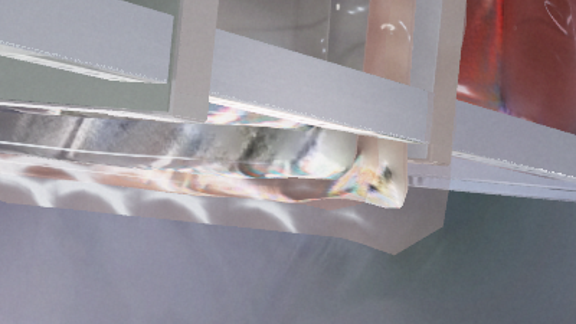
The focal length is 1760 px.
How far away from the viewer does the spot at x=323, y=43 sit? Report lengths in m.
~1.26 m
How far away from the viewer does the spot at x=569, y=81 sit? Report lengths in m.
~1.61 m
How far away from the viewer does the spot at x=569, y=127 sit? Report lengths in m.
~1.61 m
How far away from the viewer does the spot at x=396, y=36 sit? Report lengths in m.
~1.32 m
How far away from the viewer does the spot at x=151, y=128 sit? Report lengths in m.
~1.34 m
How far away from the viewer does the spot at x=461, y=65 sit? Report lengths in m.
~1.51 m
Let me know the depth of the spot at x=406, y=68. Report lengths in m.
~1.34 m
